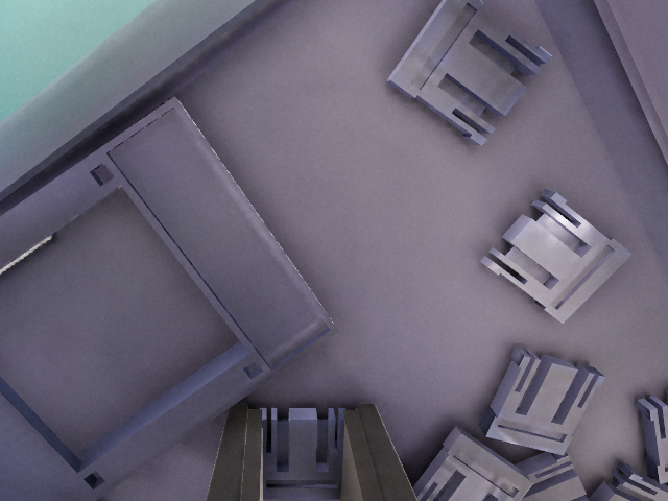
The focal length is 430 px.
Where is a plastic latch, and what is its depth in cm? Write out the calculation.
Location: (302, 470)
Endpoints: (263, 454), (343, 454)
Span in pixels = 343 - 263 = 80 px
Real span ≈ 1.7 cm
Depth = focal length · real span / span in pixels = 430 · 1.7 / 80 = 9.1 cm
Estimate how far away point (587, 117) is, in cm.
8.0
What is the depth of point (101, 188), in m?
0.072
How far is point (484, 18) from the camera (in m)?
0.071
